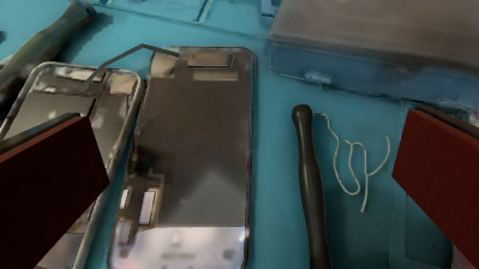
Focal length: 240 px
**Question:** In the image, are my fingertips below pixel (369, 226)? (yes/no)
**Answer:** No.

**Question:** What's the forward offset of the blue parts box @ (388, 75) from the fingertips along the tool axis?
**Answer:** In the pointing direction, the distance still to close between the jaws and the blue parts box @ (388, 75) is 88 mm.

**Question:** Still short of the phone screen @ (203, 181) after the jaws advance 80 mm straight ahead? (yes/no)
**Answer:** No.

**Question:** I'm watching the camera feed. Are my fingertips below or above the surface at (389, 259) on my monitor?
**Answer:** In the picture, the fingertips are above the surface at (389, 259).

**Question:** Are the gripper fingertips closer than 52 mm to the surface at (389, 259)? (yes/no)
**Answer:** No.

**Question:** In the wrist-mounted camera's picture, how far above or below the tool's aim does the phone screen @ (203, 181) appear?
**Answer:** On the wrist cam picture, the phone screen @ (203, 181) is away from where the fingers aim, vertically, by 51 mm down.

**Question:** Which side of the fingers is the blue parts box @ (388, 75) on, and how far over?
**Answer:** The TCP must translate sideways to align with the blue parts box @ (388, 75), by 86 mm to the right.

